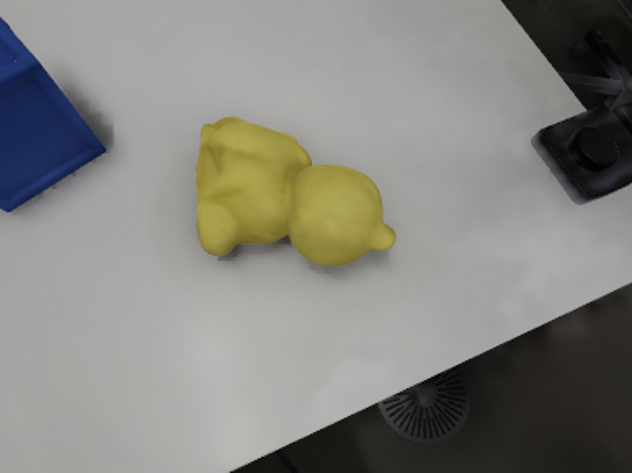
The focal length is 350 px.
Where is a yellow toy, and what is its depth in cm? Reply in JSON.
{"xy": [289, 199], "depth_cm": 14.7}
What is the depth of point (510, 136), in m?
0.20
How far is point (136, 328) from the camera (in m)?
0.15
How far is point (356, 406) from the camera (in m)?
0.15
